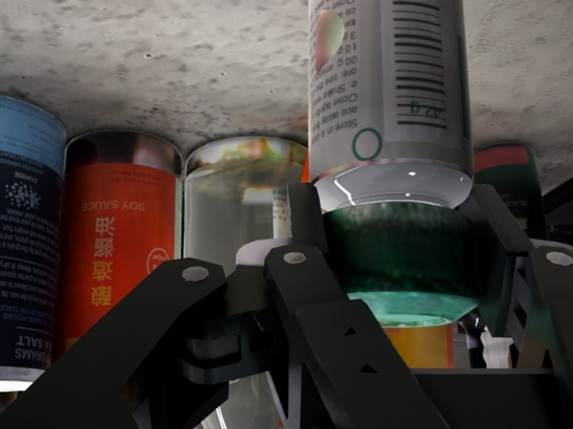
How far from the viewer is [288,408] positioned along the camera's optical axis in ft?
0.396

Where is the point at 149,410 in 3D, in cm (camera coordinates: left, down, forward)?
(2.1, 3.1, 10.4)

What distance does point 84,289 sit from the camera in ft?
1.126

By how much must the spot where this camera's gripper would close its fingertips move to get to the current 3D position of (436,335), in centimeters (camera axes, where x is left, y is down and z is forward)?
(-6.3, 7.2, 21.9)

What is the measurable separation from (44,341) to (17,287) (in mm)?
32

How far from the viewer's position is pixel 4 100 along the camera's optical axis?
33.0 centimetres

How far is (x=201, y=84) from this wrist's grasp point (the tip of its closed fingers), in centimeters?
18.3

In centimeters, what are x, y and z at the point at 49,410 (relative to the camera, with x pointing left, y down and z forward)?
(3.2, 2.6, 8.8)

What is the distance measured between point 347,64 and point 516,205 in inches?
10.50

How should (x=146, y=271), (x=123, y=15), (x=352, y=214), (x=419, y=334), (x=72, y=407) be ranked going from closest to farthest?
1. (x=72, y=407)
2. (x=352, y=214)
3. (x=123, y=15)
4. (x=146, y=271)
5. (x=419, y=334)

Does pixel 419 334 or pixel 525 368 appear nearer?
pixel 525 368

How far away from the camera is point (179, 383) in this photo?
5.00 inches

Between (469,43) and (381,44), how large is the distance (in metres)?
0.164

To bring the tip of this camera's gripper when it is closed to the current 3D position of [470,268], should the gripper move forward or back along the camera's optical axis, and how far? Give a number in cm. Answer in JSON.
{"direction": "back", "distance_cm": 2.3}

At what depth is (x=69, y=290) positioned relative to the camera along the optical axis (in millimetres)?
347

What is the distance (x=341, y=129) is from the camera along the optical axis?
15.5 cm

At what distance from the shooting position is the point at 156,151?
37.7cm

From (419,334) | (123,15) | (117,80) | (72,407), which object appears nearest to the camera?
(72,407)

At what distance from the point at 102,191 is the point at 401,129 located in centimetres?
24.4

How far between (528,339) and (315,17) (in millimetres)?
97

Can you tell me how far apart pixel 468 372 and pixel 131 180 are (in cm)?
28.7

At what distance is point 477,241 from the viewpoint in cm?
15.5

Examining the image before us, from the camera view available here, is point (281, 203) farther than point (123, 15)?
Yes

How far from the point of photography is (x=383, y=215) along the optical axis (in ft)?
0.476

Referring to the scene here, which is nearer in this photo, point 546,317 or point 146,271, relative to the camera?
point 546,317

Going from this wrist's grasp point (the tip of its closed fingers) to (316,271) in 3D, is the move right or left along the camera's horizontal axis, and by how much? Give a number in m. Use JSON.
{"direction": "left", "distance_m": 0.020}

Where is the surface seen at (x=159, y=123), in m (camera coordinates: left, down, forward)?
(0.071, -0.051, 0.369)
